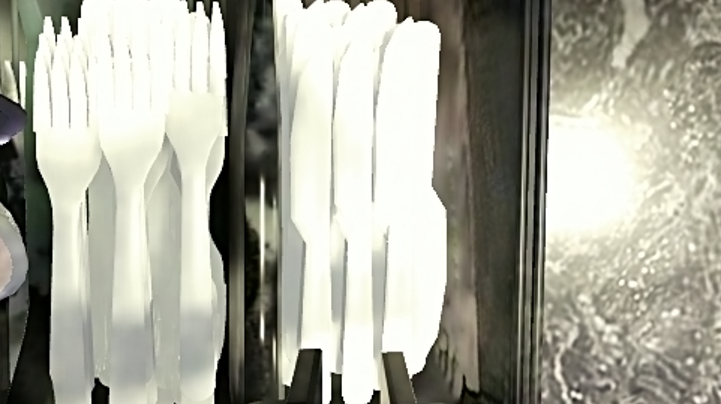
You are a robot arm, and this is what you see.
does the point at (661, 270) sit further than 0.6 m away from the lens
no

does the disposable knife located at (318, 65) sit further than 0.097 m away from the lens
yes

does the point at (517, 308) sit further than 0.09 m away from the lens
yes

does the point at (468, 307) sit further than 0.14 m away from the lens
yes

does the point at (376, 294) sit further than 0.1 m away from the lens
yes

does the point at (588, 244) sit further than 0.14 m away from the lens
yes

